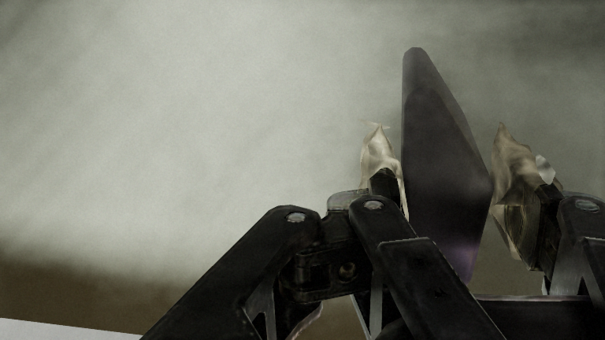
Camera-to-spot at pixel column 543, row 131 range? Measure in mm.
275mm

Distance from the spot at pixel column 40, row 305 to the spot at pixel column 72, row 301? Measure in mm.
23mm

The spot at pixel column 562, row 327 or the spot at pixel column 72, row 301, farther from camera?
The spot at pixel column 72, row 301

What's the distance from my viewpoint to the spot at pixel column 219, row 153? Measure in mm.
291mm

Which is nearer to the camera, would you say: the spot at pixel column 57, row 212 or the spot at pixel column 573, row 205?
The spot at pixel column 573, row 205

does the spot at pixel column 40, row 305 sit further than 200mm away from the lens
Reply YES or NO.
YES

